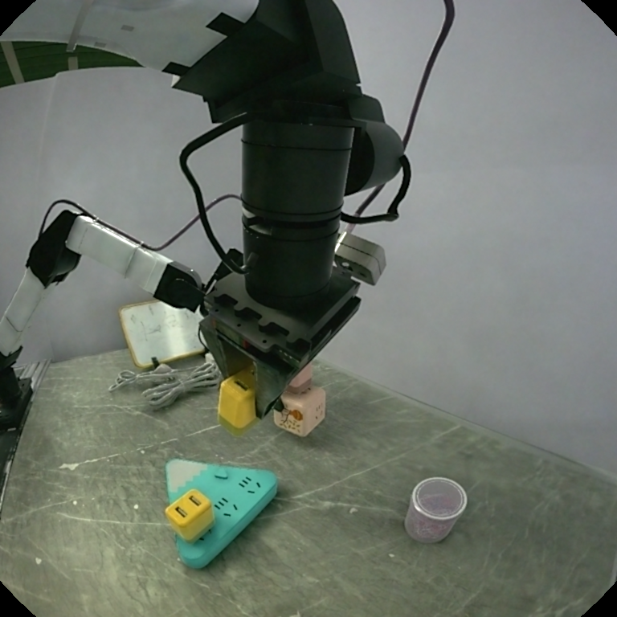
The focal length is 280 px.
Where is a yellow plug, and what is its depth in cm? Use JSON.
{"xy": [234, 394], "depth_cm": 19.1}
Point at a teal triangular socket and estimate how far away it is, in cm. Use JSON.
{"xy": [226, 494], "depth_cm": 25.7}
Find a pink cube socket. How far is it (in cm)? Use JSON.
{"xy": [310, 405], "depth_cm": 36.9}
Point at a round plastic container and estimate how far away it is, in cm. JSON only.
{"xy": [431, 531], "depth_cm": 20.4}
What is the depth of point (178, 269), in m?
0.39
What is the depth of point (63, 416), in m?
0.38
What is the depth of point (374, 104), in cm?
16.5
